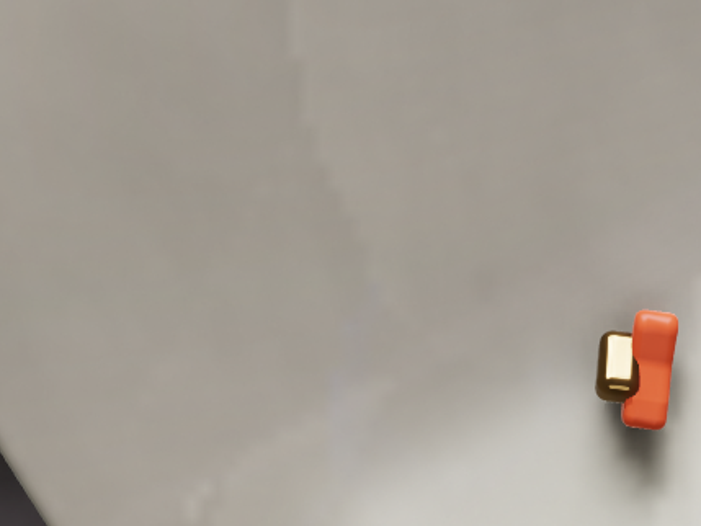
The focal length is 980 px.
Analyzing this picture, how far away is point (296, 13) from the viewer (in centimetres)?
20.1

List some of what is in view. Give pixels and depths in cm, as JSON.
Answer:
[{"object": "small block", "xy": [631, 373], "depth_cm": 18.0}]

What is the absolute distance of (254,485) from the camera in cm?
21.1

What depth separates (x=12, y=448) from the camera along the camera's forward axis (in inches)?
8.72

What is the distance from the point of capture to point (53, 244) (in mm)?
216

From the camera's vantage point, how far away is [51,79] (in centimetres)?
21.3

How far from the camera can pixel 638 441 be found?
19.2 centimetres

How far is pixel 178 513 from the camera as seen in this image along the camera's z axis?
21.5 cm
